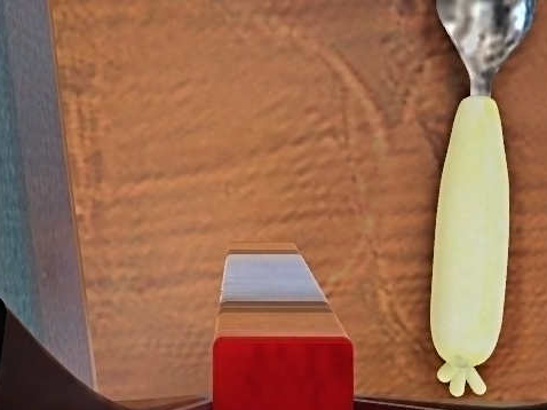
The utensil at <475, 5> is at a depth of 0.18 metres.
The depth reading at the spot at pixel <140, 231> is 0.19 metres.
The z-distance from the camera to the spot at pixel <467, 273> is 0.18 metres.
